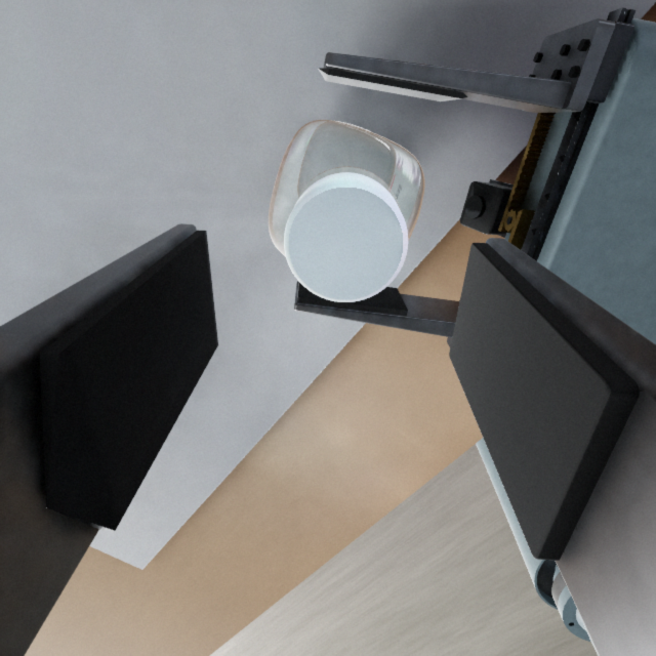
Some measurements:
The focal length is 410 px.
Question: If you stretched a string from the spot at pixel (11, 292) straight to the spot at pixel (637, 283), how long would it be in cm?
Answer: 43.7 centimetres

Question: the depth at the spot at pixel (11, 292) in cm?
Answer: 34.6 centimetres

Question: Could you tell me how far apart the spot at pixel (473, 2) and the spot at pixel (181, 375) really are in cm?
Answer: 28.9 centimetres

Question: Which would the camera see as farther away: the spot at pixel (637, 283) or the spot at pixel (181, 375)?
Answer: the spot at pixel (637, 283)

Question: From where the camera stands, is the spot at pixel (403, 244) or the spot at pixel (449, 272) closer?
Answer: the spot at pixel (403, 244)

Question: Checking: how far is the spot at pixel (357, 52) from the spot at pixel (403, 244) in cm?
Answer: 20.5 centimetres

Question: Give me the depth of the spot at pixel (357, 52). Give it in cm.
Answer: 25.9 centimetres

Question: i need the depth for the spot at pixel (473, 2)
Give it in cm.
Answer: 24.5 centimetres

